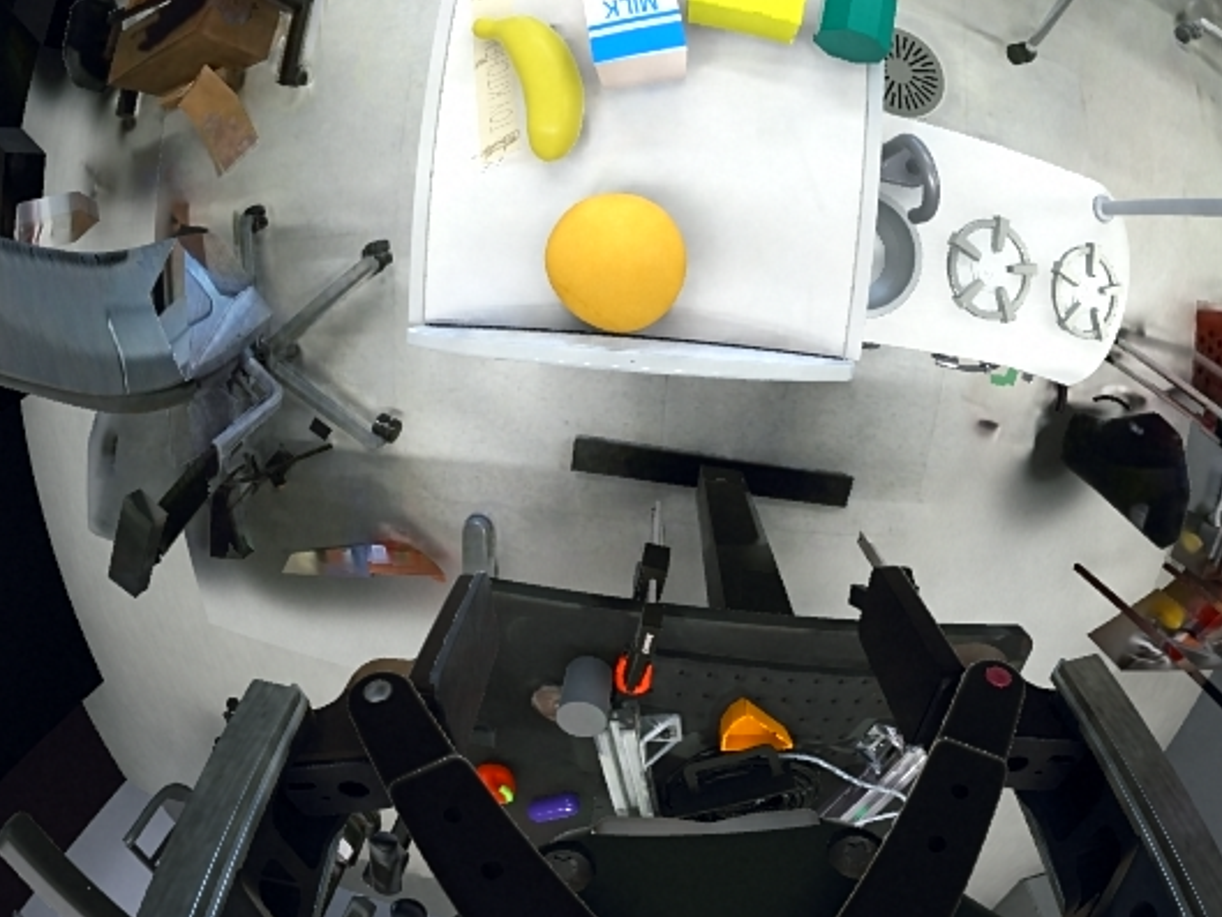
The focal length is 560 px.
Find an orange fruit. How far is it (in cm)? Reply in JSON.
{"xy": [627, 285], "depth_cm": 22.9}
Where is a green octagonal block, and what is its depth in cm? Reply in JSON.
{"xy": [846, 12], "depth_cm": 20.1}
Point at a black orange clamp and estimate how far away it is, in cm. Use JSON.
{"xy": [652, 557], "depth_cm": 51.1}
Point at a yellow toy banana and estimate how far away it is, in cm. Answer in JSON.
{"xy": [560, 109], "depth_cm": 23.2}
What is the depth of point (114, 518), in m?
0.628
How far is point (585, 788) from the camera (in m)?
0.554
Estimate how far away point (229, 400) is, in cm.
76.7
